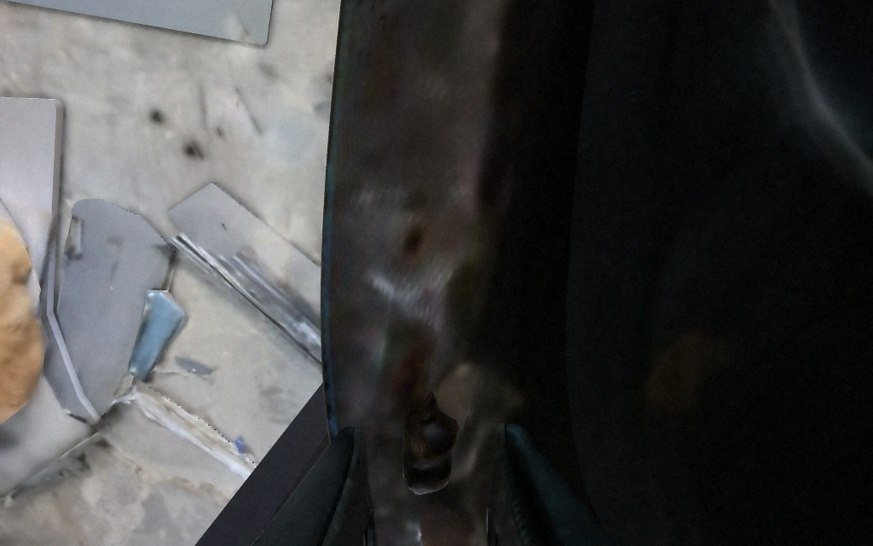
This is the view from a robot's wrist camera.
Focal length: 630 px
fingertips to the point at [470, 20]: 0.064 meters
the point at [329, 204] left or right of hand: left
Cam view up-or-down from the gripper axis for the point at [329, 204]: up
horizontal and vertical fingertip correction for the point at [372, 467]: left: 0.010 meters; down: 0.010 meters
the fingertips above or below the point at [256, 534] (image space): above
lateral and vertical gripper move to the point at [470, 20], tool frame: right: 0.006 meters; up: 0.061 meters
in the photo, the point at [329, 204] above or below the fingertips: above
